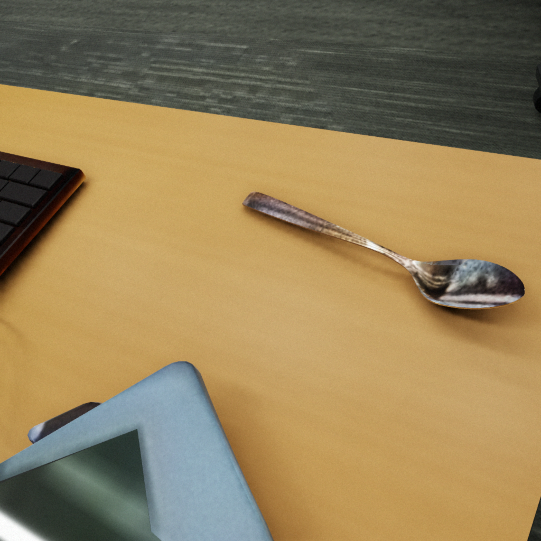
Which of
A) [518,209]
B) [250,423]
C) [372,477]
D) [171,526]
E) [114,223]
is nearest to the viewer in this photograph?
[171,526]

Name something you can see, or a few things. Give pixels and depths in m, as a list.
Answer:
- silver spoon (450, 280): 0.327 m

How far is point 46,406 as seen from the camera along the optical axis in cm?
36.6

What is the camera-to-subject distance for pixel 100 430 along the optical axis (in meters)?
0.29

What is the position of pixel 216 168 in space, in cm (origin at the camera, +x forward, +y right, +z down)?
(44.2, -4.1, -7.9)

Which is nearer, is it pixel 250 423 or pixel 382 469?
pixel 382 469

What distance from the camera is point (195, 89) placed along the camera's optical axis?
5.549 ft

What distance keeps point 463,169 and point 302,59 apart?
1356 millimetres

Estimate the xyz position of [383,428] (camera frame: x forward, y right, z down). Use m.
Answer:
(0.298, 0.059, 0.082)

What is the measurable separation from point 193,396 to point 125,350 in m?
0.10

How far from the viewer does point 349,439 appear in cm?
29.9

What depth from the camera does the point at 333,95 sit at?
150.0 centimetres

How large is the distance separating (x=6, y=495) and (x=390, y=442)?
19.5cm

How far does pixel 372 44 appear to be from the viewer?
61.75 inches

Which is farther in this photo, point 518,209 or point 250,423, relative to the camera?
point 518,209

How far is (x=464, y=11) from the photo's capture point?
5.027ft

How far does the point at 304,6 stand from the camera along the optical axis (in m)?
1.76

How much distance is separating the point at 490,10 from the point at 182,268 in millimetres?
1452
